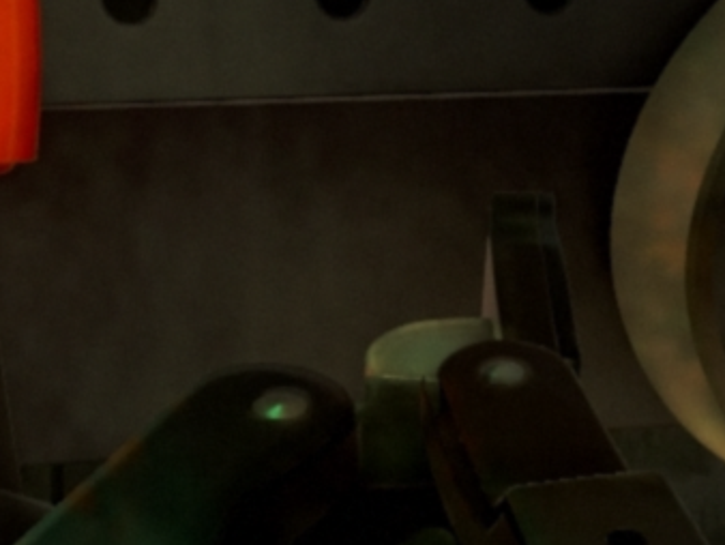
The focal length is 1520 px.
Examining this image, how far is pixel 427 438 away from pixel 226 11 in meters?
0.077

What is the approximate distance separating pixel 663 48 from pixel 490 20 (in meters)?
0.022

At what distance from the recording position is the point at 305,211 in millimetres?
199

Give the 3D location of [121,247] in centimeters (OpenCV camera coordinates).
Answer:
(-3.1, -0.3, 19.6)

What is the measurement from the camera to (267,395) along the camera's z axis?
0.121 metres

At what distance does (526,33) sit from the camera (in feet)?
0.606

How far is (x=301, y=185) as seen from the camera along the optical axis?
0.651ft

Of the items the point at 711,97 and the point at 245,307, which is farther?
the point at 245,307

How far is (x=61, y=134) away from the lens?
0.194m

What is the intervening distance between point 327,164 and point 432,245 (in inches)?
0.69

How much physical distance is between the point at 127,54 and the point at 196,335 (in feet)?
0.129

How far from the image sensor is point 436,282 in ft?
0.660

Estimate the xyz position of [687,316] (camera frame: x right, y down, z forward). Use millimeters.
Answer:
(37, 5, 175)

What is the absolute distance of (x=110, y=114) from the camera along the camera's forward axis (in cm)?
19.5

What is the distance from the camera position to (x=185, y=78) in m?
0.180

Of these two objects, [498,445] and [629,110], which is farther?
[629,110]
